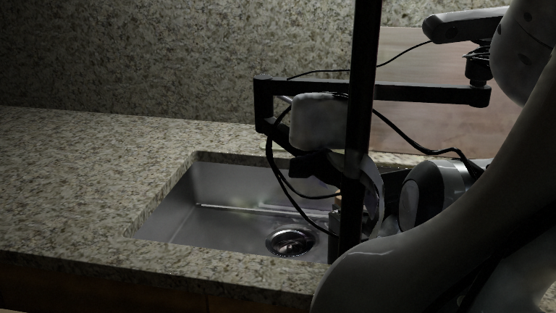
> Tell me which of the surface at (197, 174) and the surface at (334, 93) sits nearer to the lens.
surface at (334, 93)
> Tell me which of the surface at (321, 36) and the surface at (13, 276) sits nearer to the lens.
surface at (13, 276)
> Tell me which of the surface at (458, 32) and the surface at (179, 51) sits nearer to the lens.
surface at (458, 32)
> The surface at (93, 23) — depth? (Unit: meters) Just the number.
1.42
